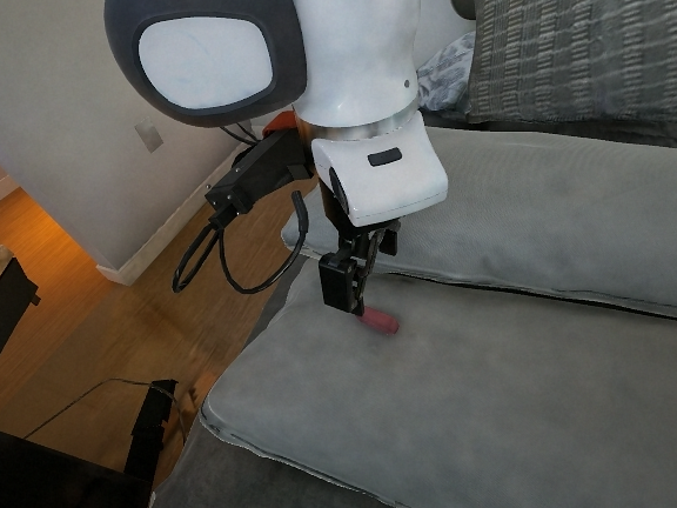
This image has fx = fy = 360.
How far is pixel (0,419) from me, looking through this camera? 1198 mm
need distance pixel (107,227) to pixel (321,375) 1341 mm
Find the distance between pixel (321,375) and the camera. 418 mm
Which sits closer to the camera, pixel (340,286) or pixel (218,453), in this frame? pixel (340,286)
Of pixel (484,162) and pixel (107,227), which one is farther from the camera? pixel (107,227)
